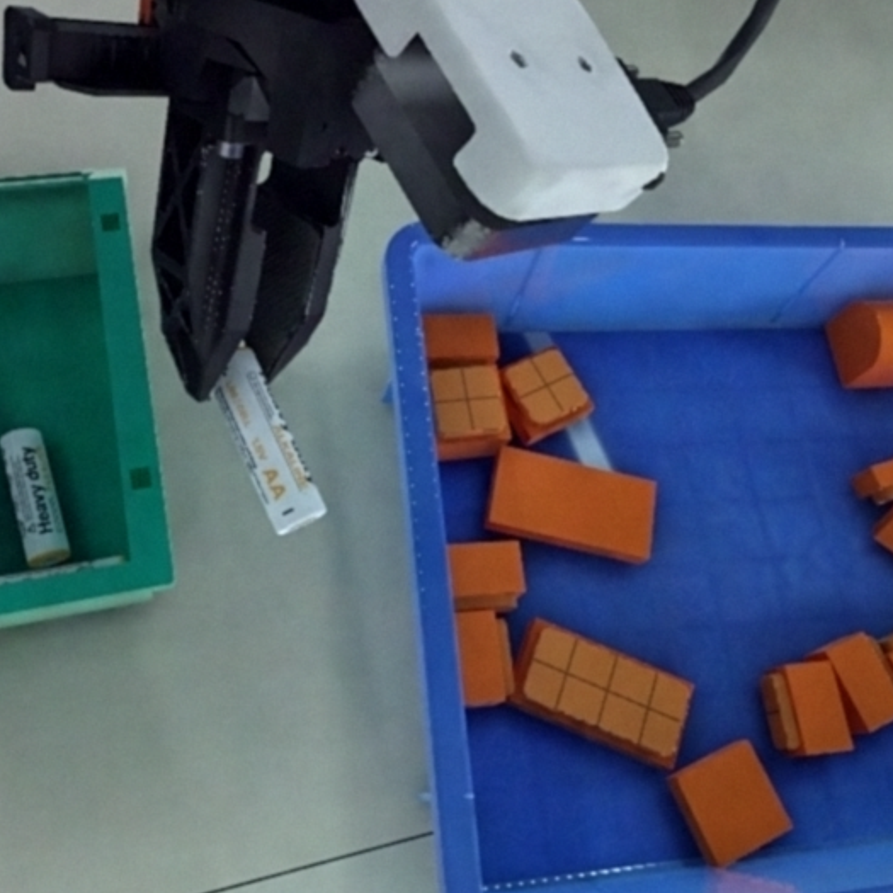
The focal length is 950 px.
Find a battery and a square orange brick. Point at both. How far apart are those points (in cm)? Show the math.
Battery: at (274, 475), depth ≈ 24.1 cm
Square orange brick: at (730, 783), depth ≈ 33.7 cm
Offset in the image plane ≈ 18.8 cm
Depth offset = 33.7 − 24.1 = 9.6 cm
Distance = √(offset in the image plane² + depth offset²) = √(18.8² + 9.6²) = 21.1 cm
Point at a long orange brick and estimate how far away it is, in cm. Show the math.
Position in the image: (594, 689)
Edge pixels: (517, 659), (681, 729)
Size in pixels = √((681 − 517)² + (729 − 659)²) = 178 px
Real size ≈ 6.4 cm
Depth = focal length × real size ÷ size in pixels = 950 × 6.4 ÷ 178 = 34.2 cm
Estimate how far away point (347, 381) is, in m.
0.39
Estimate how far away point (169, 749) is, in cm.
32.7
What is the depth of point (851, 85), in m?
0.51
